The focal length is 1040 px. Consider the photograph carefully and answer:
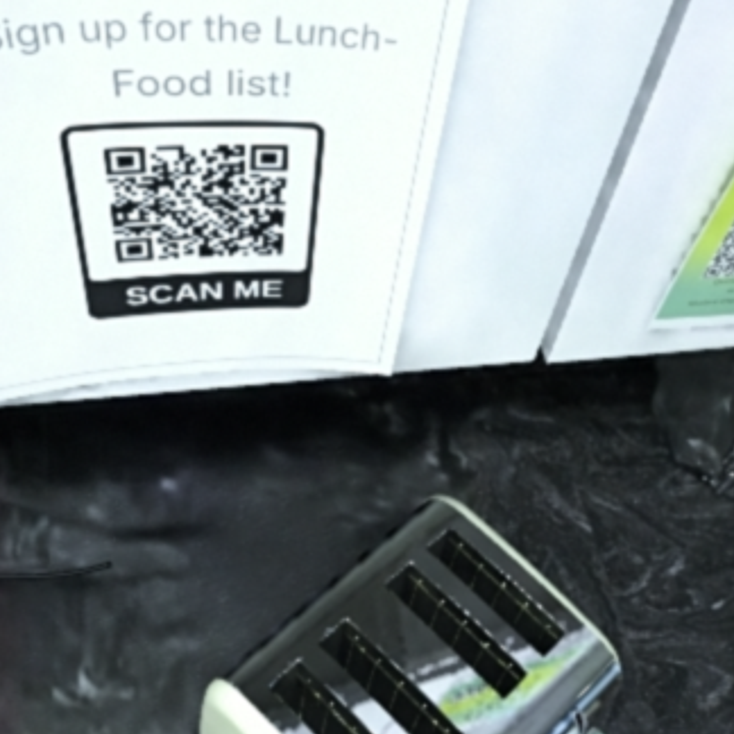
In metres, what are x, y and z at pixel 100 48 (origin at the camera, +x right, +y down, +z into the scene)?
(-0.096, -0.117, 0.402)

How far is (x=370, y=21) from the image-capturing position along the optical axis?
1.329 feet

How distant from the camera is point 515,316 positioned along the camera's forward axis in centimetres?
58.8

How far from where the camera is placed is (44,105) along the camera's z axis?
416 millimetres

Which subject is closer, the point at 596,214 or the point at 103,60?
the point at 103,60

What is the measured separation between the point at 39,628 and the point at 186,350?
1.729 feet

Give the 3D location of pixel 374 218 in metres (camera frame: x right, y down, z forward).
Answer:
(0.005, -0.069, 0.489)

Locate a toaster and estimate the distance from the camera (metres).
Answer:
[397,730], 0.771 metres

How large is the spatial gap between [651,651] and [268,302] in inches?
26.22

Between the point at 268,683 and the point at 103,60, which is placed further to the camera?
the point at 268,683

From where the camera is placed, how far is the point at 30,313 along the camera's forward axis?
50.6 centimetres

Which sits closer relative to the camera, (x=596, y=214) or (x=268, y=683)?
(x=596, y=214)

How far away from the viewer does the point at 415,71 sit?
423 mm

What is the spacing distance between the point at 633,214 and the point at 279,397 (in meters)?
0.675

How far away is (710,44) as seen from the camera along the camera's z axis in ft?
1.469

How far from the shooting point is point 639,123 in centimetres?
48.2

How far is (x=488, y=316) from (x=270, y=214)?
0.507 ft

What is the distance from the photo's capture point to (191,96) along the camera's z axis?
426 mm
